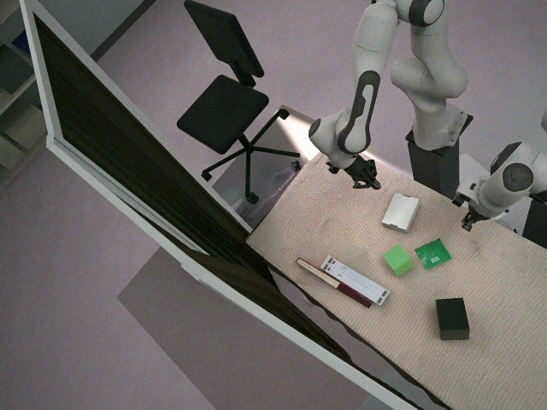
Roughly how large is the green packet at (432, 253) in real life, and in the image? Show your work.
Real size ≈ 9.2 cm
Edges: (420, 259), (445, 248)
Size in pixels = √((445 - 420)² + (259 - 248)²) = 27 px
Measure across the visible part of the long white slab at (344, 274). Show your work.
Real size ≈ 26.2 cm
Edges: (323, 261), (385, 298)
Size in pixels = √((385 - 323)² + (298 - 261)²) = 72 px
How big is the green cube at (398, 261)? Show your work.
Real size ≈ 9.5 cm
Edges: (390, 249), (406, 271)
Size in pixels = √((406 - 390)² + (271 - 249)²) = 27 px
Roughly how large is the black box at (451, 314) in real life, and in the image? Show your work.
Real size ≈ 13.2 cm
Edges: (449, 299), (456, 339)
Size in pixels = √((456 - 449)² + (339 - 299)²) = 41 px
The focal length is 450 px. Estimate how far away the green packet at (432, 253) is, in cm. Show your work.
Distance from the camera = focal length · real size / size in pixels = 450 · 9.2 / 27 = 153.3 cm
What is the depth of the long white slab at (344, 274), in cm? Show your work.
Distance from the camera = focal length · real size / size in pixels = 450 · 26.2 / 72 = 163.8 cm
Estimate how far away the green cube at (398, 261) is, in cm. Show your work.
Distance from the camera = focal length · real size / size in pixels = 450 · 9.5 / 27 = 158.3 cm
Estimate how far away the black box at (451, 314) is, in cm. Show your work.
Distance from the camera = focal length · real size / size in pixels = 450 · 13.2 / 41 = 144.9 cm
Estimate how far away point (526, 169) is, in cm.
105.7
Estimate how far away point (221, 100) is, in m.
2.659
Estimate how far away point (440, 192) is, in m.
1.977
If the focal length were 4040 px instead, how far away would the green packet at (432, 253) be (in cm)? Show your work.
Distance from the camera = focal length · real size / size in pixels = 4040 · 9.2 / 27 = 1376.6 cm
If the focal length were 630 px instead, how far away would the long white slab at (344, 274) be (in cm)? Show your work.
Distance from the camera = focal length · real size / size in pixels = 630 · 26.2 / 72 = 229.2 cm
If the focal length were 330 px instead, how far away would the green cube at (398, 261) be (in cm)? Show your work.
Distance from the camera = focal length · real size / size in pixels = 330 · 9.5 / 27 = 116.1 cm
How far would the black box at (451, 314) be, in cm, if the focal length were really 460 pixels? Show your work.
Distance from the camera = focal length · real size / size in pixels = 460 · 13.2 / 41 = 148.1 cm
